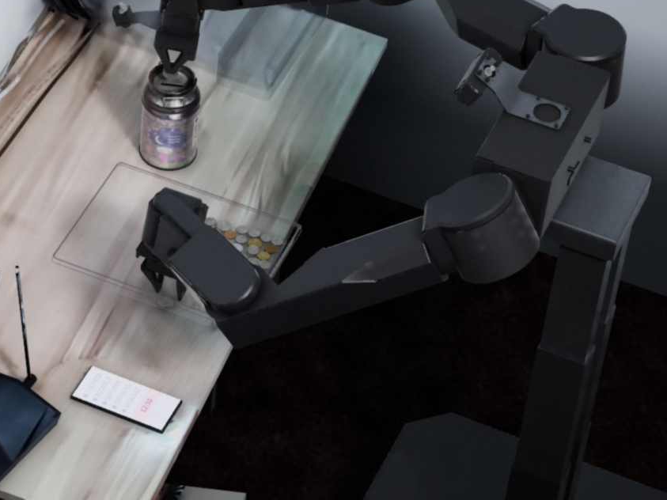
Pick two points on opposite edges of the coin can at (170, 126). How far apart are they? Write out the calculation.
True size ≈ 9.1 cm
Opposite edges: (141, 124), (197, 128)
Size in pixels = √((197 − 141)² + (128 − 124)²) = 56 px
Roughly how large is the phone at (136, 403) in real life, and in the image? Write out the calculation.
True size ≈ 15.4 cm
Opposite edges: (79, 381), (173, 417)
Size in pixels = √((173 − 79)² + (417 − 381)²) = 101 px
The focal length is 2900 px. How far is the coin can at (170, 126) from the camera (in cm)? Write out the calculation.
Distance from the camera = focal length × true size ÷ size in pixels = 2900 × 9.1 ÷ 56 = 471.2 cm
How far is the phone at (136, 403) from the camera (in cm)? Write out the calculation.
Distance from the camera = focal length × true size ÷ size in pixels = 2900 × 15.4 ÷ 101 = 442.2 cm
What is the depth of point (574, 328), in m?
4.235
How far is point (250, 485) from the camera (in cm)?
521.6
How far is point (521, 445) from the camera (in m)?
4.439
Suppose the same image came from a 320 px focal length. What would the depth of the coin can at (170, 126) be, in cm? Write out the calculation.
Distance from the camera = focal length × true size ÷ size in pixels = 320 × 9.1 ÷ 56 = 52.0 cm
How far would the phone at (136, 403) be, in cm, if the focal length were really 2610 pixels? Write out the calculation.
Distance from the camera = focal length × true size ÷ size in pixels = 2610 × 15.4 ÷ 101 = 398.0 cm
